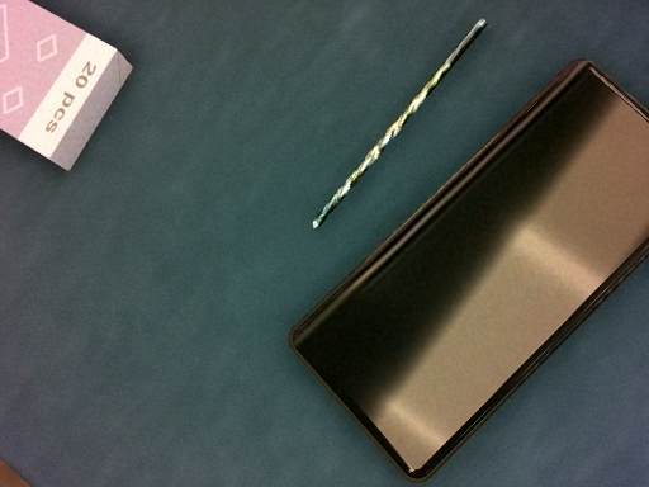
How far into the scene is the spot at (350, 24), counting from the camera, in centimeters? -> 36.0
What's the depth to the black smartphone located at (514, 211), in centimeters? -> 33.1
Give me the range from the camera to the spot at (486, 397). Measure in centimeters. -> 32.0
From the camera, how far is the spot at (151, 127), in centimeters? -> 36.1
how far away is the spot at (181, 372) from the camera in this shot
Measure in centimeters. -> 34.3
